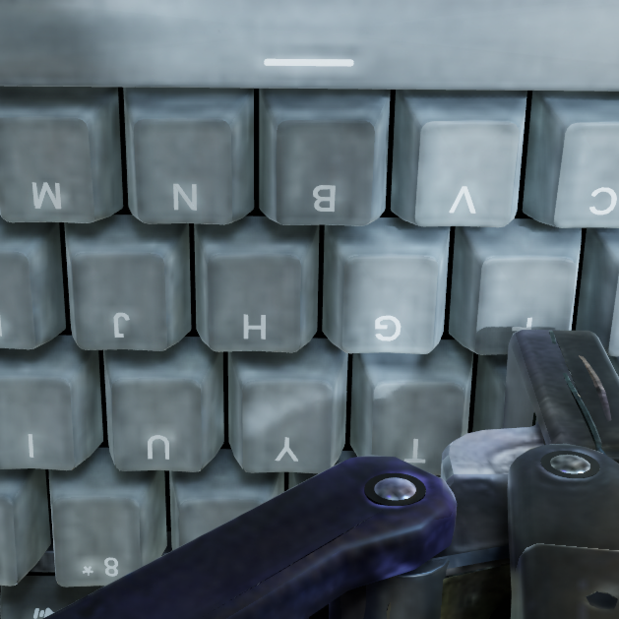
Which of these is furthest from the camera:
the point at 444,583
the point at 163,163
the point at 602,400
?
the point at 163,163

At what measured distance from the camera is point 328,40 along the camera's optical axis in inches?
6.15

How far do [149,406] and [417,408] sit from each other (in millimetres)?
39

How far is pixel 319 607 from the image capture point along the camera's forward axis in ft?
0.35

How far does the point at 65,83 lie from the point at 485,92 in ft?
0.19

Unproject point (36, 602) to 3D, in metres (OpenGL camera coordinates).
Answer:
(-0.044, -0.047, -0.192)

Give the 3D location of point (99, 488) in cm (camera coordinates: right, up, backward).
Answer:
(-3.2, -2.7, -18.1)

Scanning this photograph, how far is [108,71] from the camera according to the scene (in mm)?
158

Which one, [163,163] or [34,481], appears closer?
[163,163]

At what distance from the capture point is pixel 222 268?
16.9 cm

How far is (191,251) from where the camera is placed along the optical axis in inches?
7.27

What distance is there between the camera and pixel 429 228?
0.17m

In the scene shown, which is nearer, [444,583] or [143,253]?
[444,583]

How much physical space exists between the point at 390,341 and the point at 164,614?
0.08 m

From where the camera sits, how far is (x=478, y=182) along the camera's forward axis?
0.542 ft

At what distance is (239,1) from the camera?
0.504 ft

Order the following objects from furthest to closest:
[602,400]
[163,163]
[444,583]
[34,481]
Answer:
1. [34,481]
2. [163,163]
3. [602,400]
4. [444,583]

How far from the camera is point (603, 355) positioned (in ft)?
0.51

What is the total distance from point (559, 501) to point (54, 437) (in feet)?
0.28

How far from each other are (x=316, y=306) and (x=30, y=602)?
6.8cm

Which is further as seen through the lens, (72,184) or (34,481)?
(34,481)

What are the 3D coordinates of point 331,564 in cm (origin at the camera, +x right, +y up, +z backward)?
(0.2, -2.3, -10.8)
